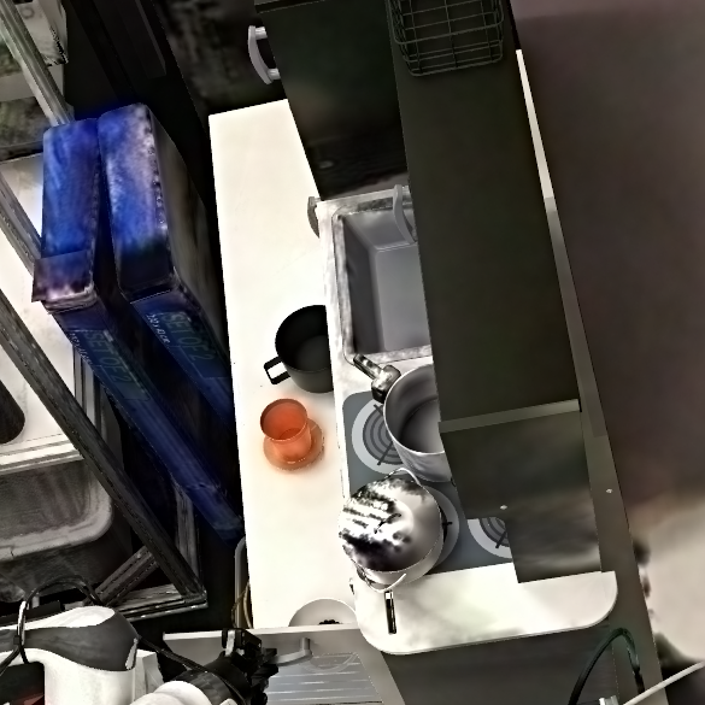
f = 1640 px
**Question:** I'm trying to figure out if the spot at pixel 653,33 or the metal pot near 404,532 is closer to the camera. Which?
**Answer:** the metal pot near 404,532

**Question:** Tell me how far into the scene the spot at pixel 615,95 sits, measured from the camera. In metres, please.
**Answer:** approx. 2.28 m

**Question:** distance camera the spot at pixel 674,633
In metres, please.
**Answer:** approx. 1.87 m

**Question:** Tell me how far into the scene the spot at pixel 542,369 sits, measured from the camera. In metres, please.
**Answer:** approx. 1.59 m

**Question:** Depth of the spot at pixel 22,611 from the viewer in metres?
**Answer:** approx. 1.76 m

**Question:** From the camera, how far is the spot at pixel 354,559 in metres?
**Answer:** approx. 1.88 m

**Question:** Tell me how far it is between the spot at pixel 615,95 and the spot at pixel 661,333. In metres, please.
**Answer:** approx. 0.39 m

